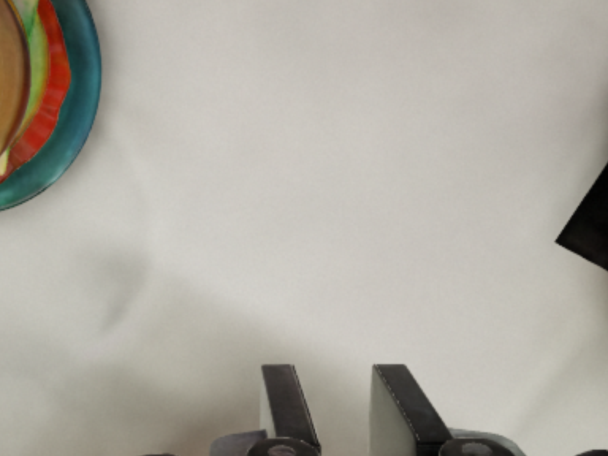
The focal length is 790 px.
Question: What distance separates the spot at pixel 353,127 from the camera in centimetres? Digits only.
Answer: 28.1

Question: How far from the camera would you say the spot at pixel 402,87 is in centimetres? Digits only.
Answer: 27.9

Question: From the viewpoint of this shot, is the spot at pixel 282,271 under 40 centimetres away? (yes/no)
Answer: Yes.

Question: Tell me the distance from the camera to the spot at pixel 48,336. (in centimetres) Digits only.
Answer: 28.8

Question: How much distance lies between the spot at pixel 402,87 and the spot at pixel 225,399, point to point in centimetres? Digits only.
Answer: 13.0

Question: Give me the range from the camera to the spot at pixel 523,246. (in centimetres) Digits only.
Answer: 29.3

Question: From the viewpoint of this shot, is the spot at pixel 225,399 under 50 centimetres away? (yes/no)
Answer: Yes.

